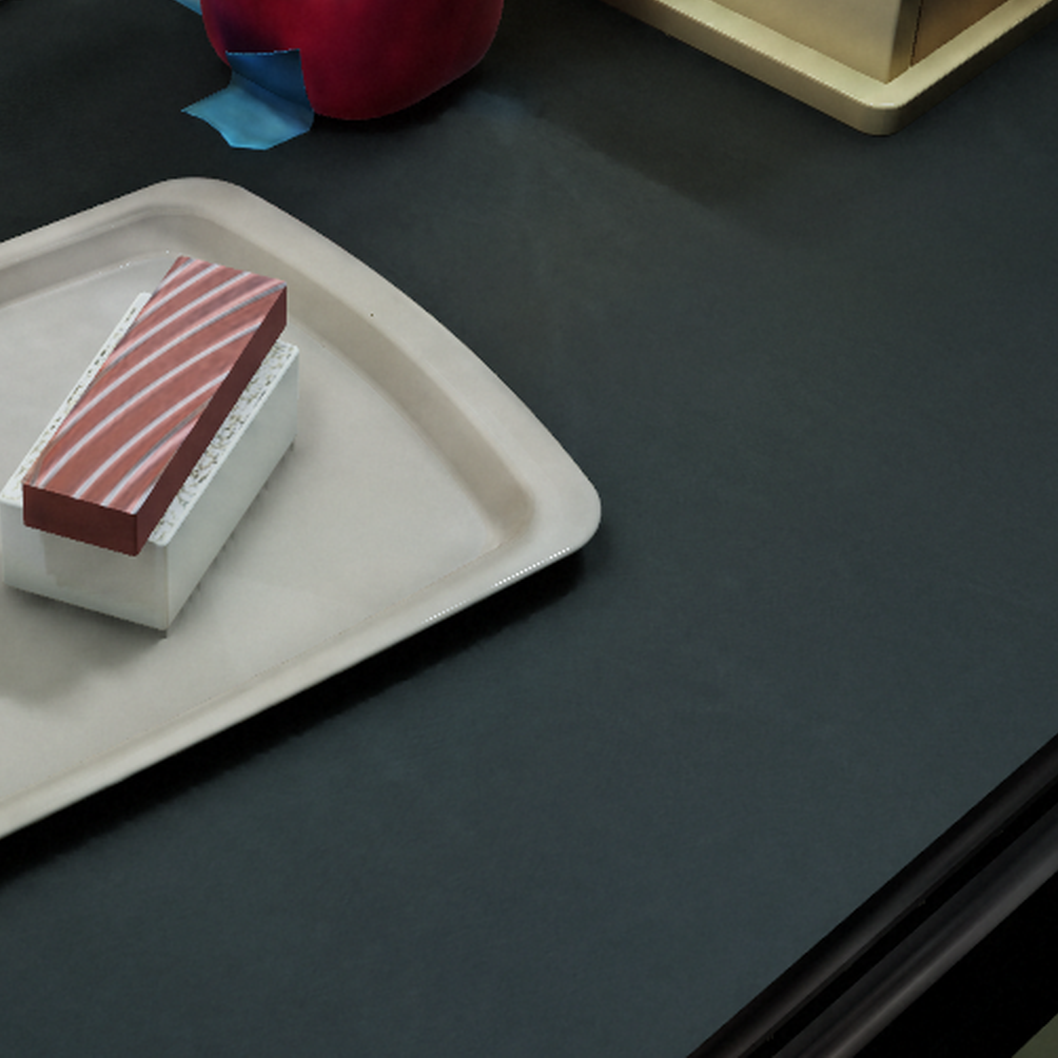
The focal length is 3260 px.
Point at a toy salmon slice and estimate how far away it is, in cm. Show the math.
Position in the image: (201, 369)
Opposite edges: (101, 368), (211, 440)
Span in pixels = √((211 - 101)² + (440 - 368)²) = 131 px
True span ≈ 2.6 cm
Distance from the camera = focal length · true span / span in pixels = 3260 · 2.6 / 131 = 64.7 cm
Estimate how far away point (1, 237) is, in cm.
73.1
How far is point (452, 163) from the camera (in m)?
0.76
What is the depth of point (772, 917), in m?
0.58
